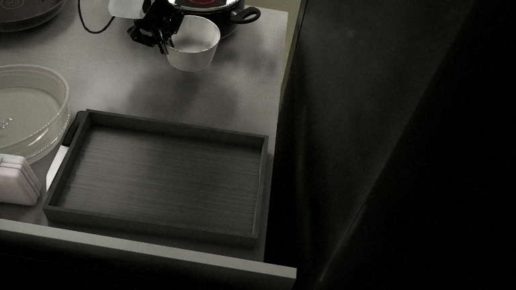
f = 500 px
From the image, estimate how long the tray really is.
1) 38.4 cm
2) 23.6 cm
1
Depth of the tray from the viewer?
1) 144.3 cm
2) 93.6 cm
2
